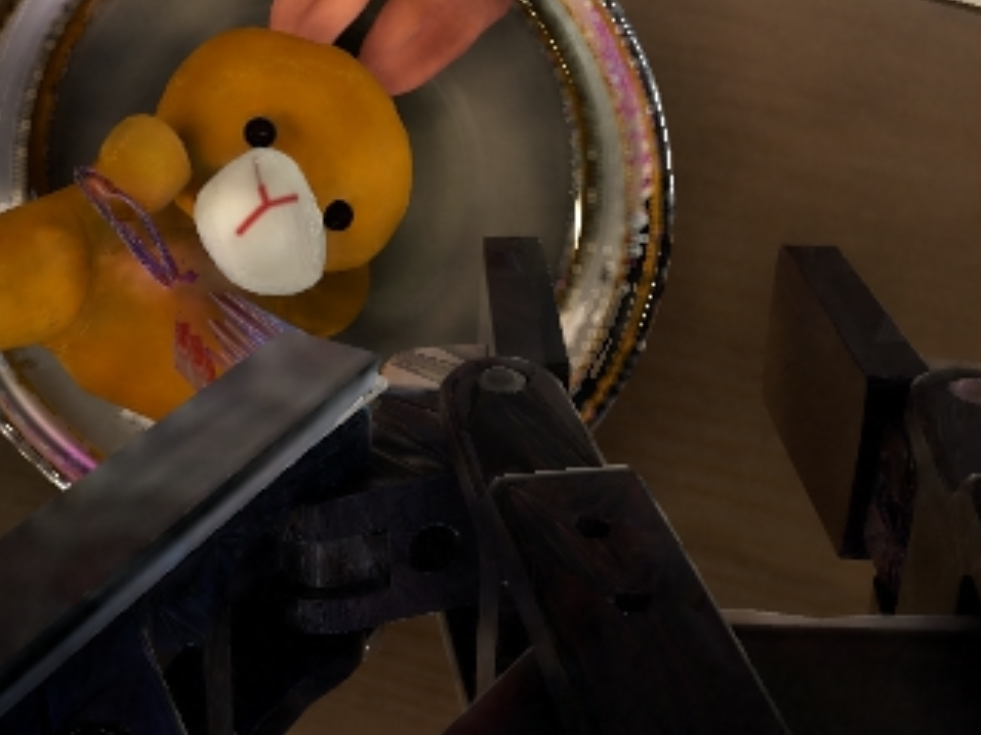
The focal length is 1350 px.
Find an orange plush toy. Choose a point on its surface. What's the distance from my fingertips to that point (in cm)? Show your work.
Where the fingertips would meet: pixel (652, 316), depth ≈ 17.1 cm
Orange plush toy: pixel (142, 327), depth ≈ 17.4 cm
Forward = object depth - fingertip depth = 17.4 - 17.1 = 0.3 cm
Right of the fingertips ≈ -6.5 cm
Down from the fingertips ≈ 0.2 cm
Straight-line distance = √(forward² + right² + down²) = √(0.3² + (-6.5)² + 0.2²) = 6.5 cm
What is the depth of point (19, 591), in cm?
9.0
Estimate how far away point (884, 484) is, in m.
0.134
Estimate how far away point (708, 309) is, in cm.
20.4
